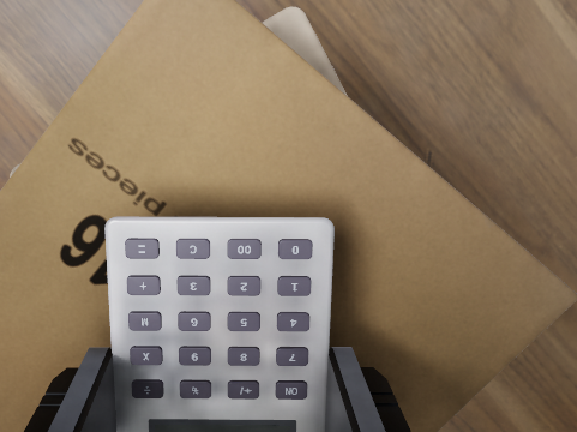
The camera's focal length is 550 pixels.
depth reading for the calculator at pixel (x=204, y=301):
13.3 cm.
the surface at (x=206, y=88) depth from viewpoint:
14.5 cm.
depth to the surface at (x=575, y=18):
34.7 cm.
